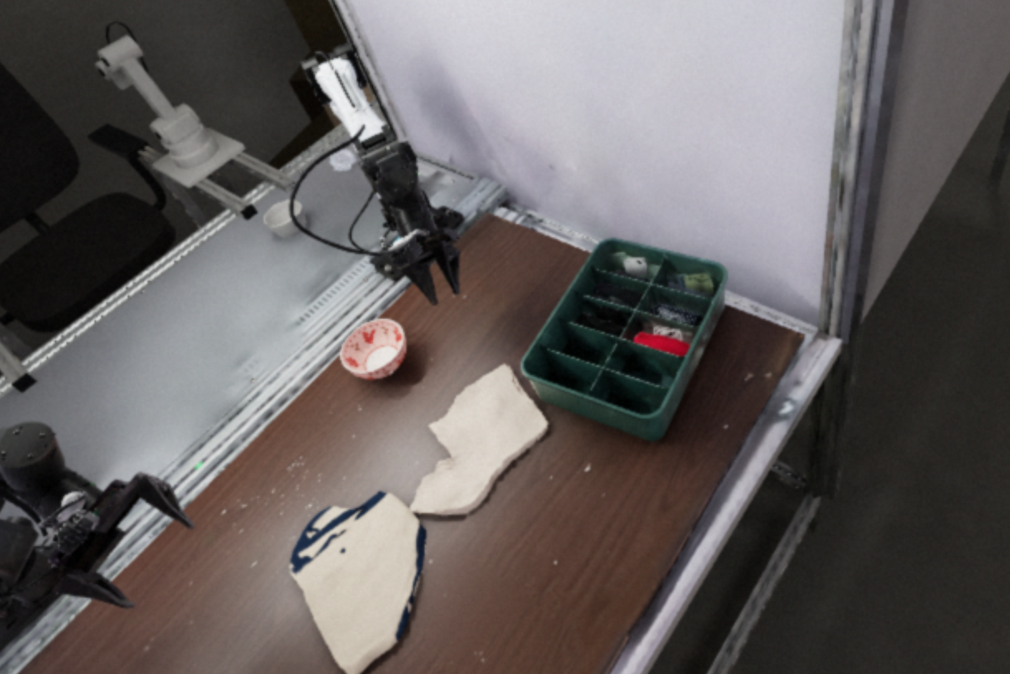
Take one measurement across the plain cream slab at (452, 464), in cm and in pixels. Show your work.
Real size ≈ 24.2 cm
Opposite edges: (409, 508), (525, 392)
Size in pixels = sqrt((525 - 409)^2 + (508 - 392)^2) = 164 px
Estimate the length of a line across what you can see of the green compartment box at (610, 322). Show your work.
Real size ≈ 24.3 cm
Opposite edges: (560, 299), (698, 363)
Size in pixels = sqrt((698 - 560)^2 + (363 - 299)^2) = 152 px
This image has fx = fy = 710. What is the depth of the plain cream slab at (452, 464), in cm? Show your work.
Distance from the camera = focal length * real size / size in pixels = 710 * 24.2 / 164 = 104.8 cm
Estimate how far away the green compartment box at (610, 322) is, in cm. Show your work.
Distance from the camera = focal length * real size / size in pixels = 710 * 24.3 / 152 = 113.5 cm
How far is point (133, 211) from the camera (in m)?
2.237
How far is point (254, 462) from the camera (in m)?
1.150
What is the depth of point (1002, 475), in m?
1.642
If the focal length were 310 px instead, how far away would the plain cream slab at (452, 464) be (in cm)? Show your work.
Distance from the camera = focal length * real size / size in pixels = 310 * 24.2 / 164 = 45.7 cm
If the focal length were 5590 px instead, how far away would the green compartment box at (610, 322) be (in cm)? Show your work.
Distance from the camera = focal length * real size / size in pixels = 5590 * 24.3 / 152 = 893.7 cm
